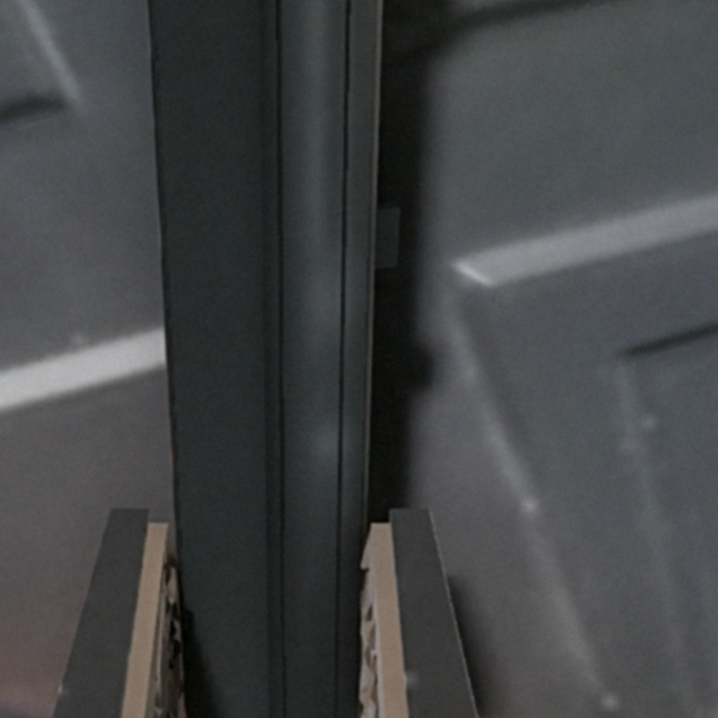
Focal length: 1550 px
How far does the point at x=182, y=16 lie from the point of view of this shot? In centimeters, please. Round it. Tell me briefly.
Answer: Along the camera's viewing axis, the point at x=182, y=16 is 13 cm out.
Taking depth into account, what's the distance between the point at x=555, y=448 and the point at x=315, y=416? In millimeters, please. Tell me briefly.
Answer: distance from the point at x=555, y=448 to the point at x=315, y=416 is roughly 57 mm
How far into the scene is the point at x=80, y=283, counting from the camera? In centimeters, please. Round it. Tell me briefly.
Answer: The camera sees the point at x=80, y=283 at a depth of 17 cm.
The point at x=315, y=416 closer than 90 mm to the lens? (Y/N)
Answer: N
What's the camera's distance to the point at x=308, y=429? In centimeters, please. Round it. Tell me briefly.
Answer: Measured from the camera, the point at x=308, y=429 is 15 cm away.
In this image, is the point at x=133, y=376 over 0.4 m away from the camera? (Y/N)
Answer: N
